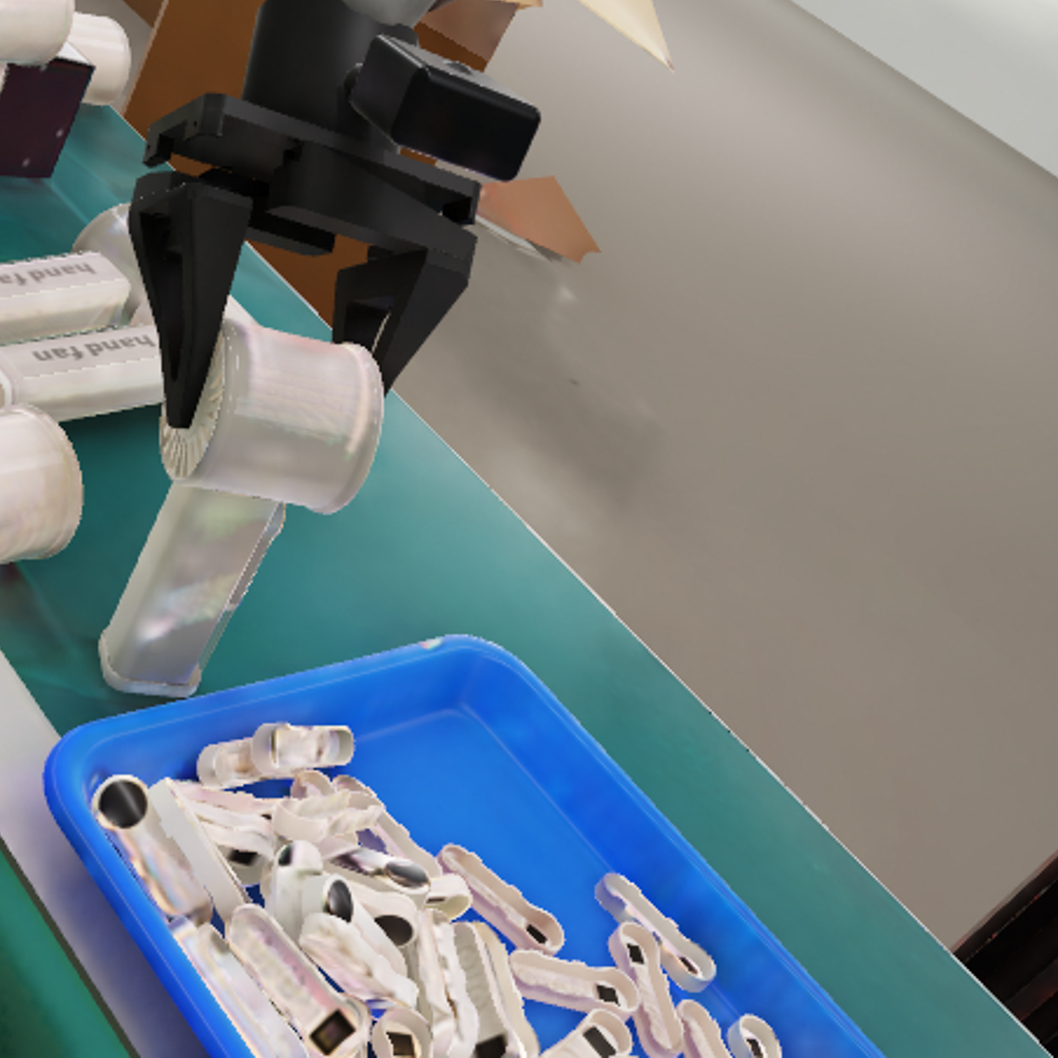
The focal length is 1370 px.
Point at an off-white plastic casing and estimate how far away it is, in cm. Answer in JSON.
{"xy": [504, 900], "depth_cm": 51.2}
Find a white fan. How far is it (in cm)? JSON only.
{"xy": [214, 509], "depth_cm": 46.7}
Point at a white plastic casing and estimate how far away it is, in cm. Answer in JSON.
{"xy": [190, 843], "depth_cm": 42.7}
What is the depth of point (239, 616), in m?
0.58
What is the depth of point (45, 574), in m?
0.55
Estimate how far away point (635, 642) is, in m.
0.72
